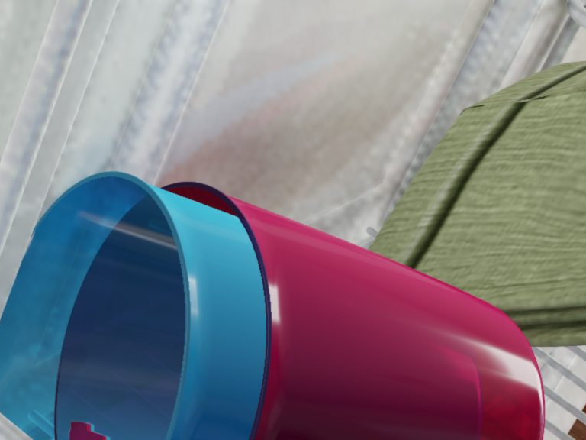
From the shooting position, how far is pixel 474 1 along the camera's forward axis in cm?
50.4

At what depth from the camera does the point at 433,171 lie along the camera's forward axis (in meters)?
0.464

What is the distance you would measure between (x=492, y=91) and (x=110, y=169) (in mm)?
187

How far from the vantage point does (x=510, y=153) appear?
1.467 feet

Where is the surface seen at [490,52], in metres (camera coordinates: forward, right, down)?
(0.528, 0.058, -0.049)

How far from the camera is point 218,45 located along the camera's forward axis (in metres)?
0.375

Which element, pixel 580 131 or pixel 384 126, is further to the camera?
pixel 384 126

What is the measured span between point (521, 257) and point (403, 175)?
0.450 feet

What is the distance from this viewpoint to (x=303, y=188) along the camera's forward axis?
46.7 centimetres

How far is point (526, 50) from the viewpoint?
53.9 centimetres

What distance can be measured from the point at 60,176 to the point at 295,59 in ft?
0.234

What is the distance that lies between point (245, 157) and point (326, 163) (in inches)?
1.97

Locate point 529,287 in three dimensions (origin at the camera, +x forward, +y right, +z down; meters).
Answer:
(0.400, 0.052, 0.015)

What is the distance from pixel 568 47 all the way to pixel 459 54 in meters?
0.048

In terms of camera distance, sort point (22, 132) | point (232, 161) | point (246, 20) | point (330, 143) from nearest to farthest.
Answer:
point (22, 132), point (246, 20), point (232, 161), point (330, 143)

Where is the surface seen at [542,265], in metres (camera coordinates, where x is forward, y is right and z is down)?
(0.406, 0.056, 0.010)

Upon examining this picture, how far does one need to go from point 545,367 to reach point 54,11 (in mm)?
700

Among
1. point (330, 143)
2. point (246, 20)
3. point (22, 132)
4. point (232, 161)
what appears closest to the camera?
point (22, 132)

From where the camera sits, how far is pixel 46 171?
0.340m

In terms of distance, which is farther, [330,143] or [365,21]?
[330,143]

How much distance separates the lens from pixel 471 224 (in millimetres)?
437

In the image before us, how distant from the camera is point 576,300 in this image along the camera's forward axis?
15.11 inches

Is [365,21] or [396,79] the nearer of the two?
[365,21]
